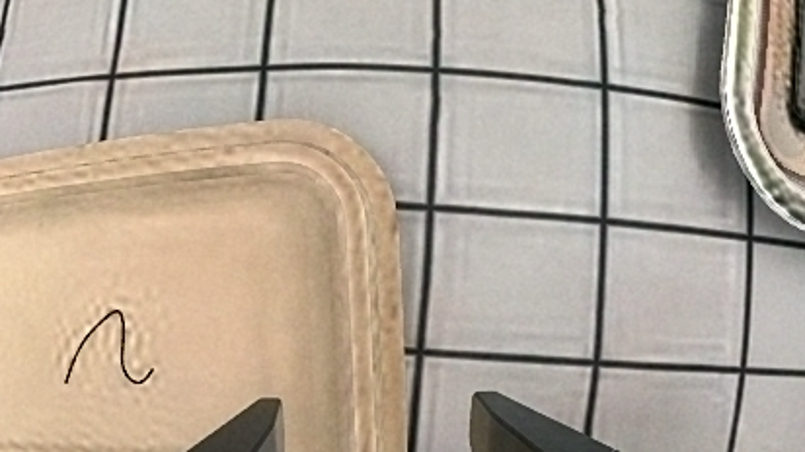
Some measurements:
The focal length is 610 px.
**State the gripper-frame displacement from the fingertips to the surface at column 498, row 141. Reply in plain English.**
The three-part move needed to put the fingertips on the surface at column 498, row 141 is 36 millimeters to the right, 48 millimeters up and 63 millimeters forward.

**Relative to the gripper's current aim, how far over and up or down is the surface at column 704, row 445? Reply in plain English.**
Along its own axes, the gripper should go toward the surface at column 704, row 445 by 98 millimeters to the right and 29 millimeters down.

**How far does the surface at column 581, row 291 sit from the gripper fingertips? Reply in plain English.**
The straight-line distance between the gripper tips and the surface at column 581, row 291 is 76 millimeters.

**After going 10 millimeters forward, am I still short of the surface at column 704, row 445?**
yes

